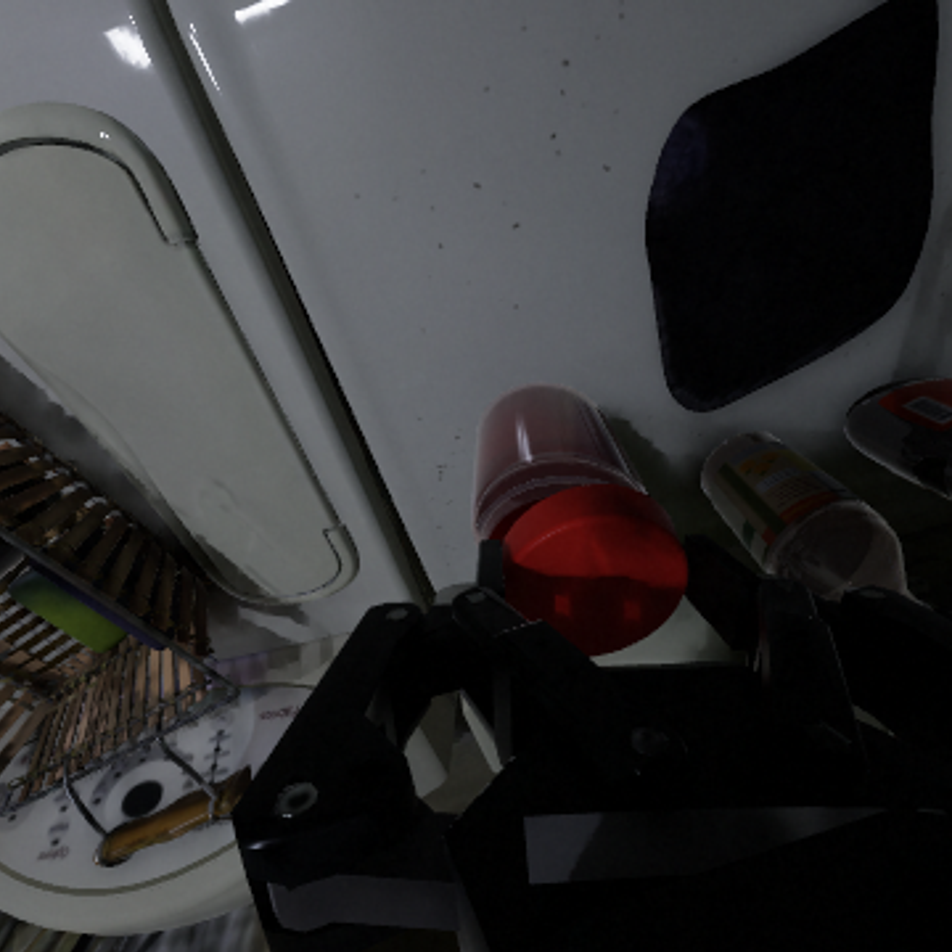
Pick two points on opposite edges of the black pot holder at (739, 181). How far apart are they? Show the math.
Physical size ≈ 16.8 cm
Edges: (741, 79), (870, 324)
Size in the image = √((870 - 741)² + (324 - 79)²) = 277 px
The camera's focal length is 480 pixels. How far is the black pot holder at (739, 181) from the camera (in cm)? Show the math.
Distance = focal length × physical size / size in the image = 480 × 16.8 / 277 = 29.1 cm
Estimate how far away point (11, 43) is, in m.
0.22
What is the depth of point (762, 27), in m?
0.25
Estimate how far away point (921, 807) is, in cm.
6.4
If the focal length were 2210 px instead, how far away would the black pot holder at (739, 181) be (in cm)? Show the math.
Distance = focal length × physical size / size in the image = 2210 × 16.8 / 277 = 134.0 cm
